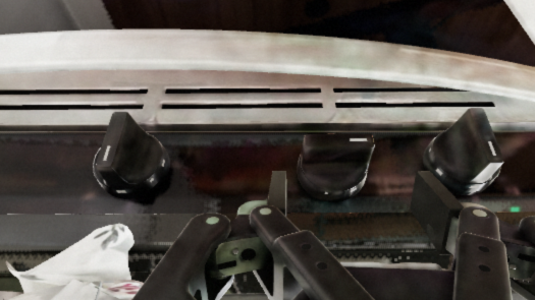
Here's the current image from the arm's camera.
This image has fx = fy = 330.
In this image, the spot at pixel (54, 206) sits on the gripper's left.
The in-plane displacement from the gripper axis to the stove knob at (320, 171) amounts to 0.8 centimetres left and 2.0 centimetres down.
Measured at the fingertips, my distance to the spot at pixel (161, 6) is 33.5 centimetres.
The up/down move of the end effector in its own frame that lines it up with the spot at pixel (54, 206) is 4.6 centimetres down.
